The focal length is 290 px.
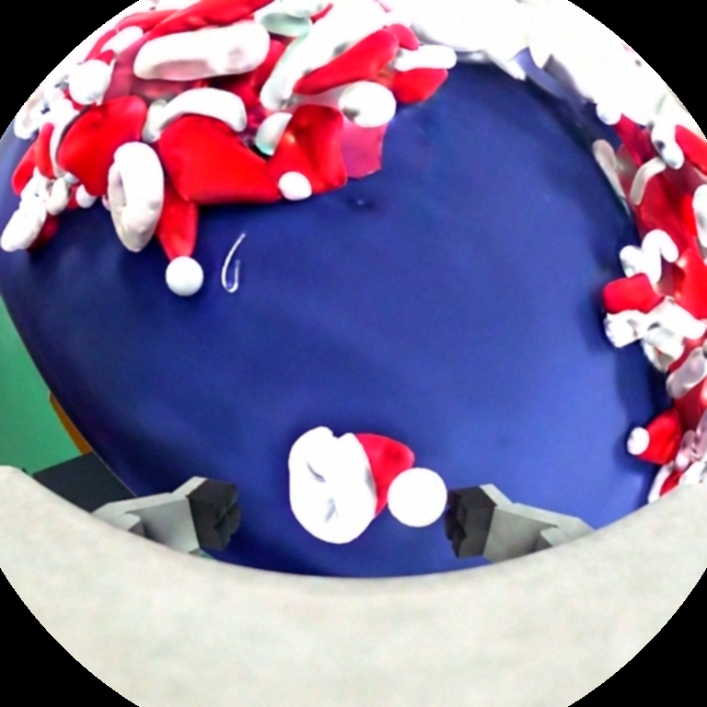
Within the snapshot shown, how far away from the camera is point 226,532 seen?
0.224 feet

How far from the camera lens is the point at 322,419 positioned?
0.347 ft

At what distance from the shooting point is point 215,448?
0.346 feet

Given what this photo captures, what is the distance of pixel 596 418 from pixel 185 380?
7.74 inches

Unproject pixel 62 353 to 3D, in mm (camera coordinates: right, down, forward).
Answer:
(-171, 0, 105)

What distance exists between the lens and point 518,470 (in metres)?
0.106

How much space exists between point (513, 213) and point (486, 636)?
14.3 cm

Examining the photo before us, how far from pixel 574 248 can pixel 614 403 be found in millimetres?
85

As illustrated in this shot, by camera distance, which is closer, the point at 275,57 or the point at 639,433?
the point at 275,57

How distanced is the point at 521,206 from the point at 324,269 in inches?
3.86

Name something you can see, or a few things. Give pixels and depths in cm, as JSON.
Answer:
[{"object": "little hat", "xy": [239, 52], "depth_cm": 5.0}]

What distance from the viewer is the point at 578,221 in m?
0.107

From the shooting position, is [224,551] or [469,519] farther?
[224,551]

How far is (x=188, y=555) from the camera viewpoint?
0.106 feet

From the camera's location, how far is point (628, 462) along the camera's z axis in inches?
4.20

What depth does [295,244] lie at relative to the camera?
106 mm

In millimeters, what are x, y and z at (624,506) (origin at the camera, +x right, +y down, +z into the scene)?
(179, 101, 107)
